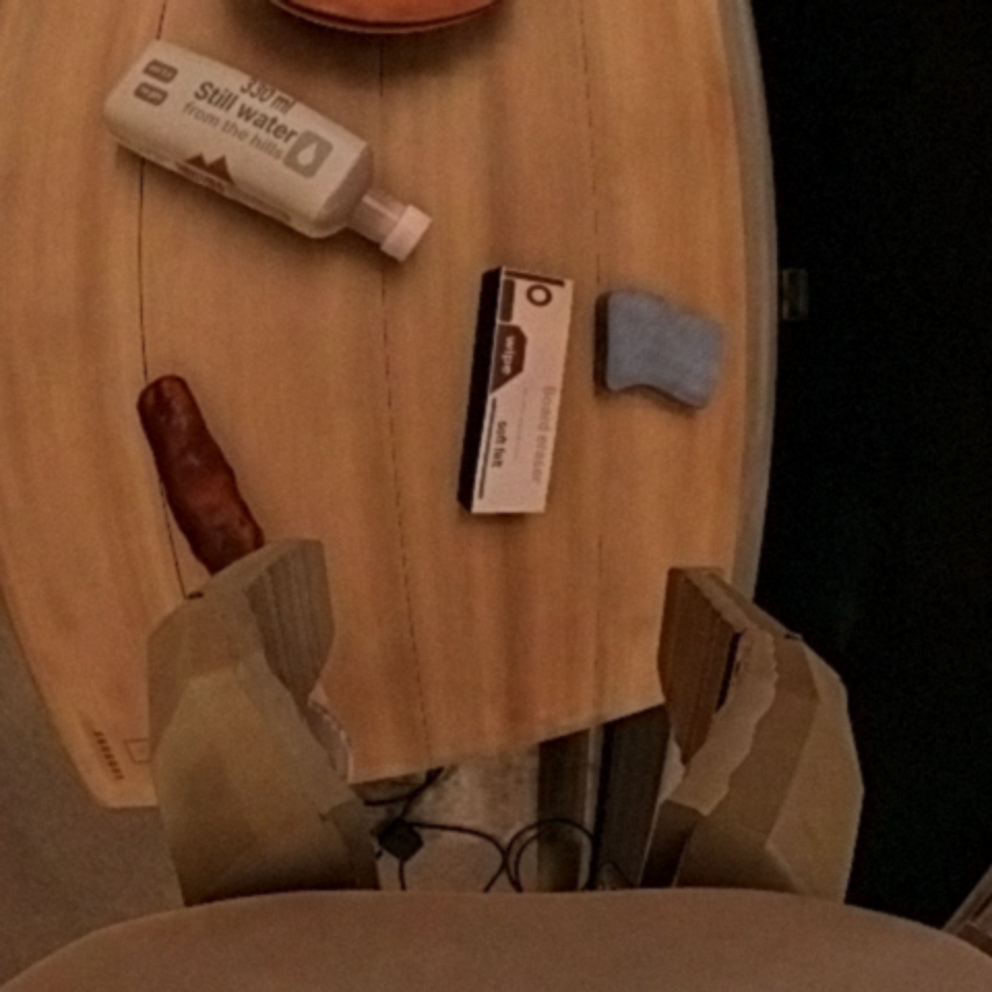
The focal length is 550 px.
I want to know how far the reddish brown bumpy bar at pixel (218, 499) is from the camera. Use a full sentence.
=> Relative to the camera, the reddish brown bumpy bar sits at a depth of 28.2cm.
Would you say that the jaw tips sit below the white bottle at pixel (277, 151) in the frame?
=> Yes.
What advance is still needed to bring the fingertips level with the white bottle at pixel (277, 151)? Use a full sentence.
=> Projected onto the approach axis, the distance from the fingertips to the white bottle at pixel (277, 151) comes to 14.0cm.
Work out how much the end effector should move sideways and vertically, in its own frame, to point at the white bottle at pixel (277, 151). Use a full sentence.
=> To center the white bottle at pixel (277, 151) on the tool axis, the gripper moves 12.0cm left and 17.4cm up.
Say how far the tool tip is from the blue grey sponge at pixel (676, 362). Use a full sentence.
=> From the end effector fingertips to the blue grey sponge it is 30.1cm.
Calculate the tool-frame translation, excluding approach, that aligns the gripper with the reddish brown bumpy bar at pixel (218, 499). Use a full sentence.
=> The alignment correction needed for the reddish brown bumpy bar at pixel (218, 499) in the end effector's frame is 16.7cm left and 1.5cm down.
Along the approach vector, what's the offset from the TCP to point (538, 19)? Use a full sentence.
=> To be level with point (538, 19), the gripper must still advance 25.3cm.
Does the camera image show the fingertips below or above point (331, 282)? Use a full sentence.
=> The fingertips appear below point (331, 282) in the camera image.
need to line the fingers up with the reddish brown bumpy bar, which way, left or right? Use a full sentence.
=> The reddish brown bumpy bar lies to the gripper's left.
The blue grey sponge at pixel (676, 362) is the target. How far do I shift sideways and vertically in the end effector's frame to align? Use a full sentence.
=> The in-plane displacement from the gripper axis to the blue grey sponge at pixel (676, 362) amounts to 12.3cm right and 5.3cm up.
